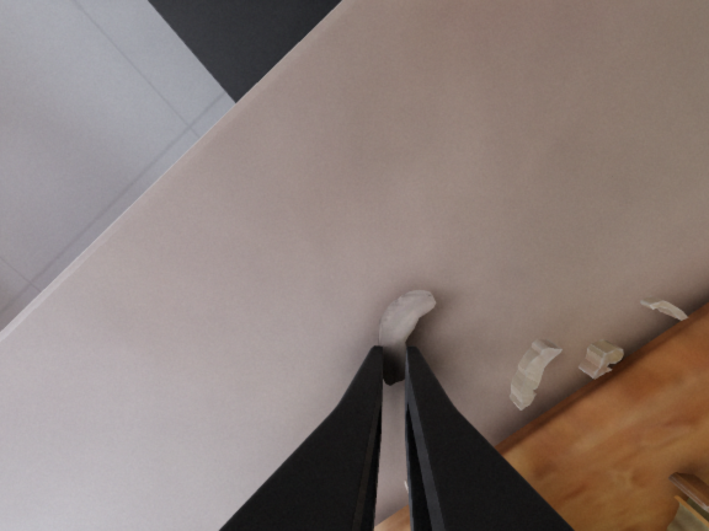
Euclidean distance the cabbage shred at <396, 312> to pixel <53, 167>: 113.1 centimeters
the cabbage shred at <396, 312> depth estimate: 10.0 centimeters
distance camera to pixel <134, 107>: 89.3 centimeters
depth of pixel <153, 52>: 85.2 centimeters
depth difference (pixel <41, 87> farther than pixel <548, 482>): 81.2 centimeters
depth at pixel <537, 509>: 4.6 centimeters
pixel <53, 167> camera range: 96.0 centimeters
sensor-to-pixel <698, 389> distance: 8.1 centimeters
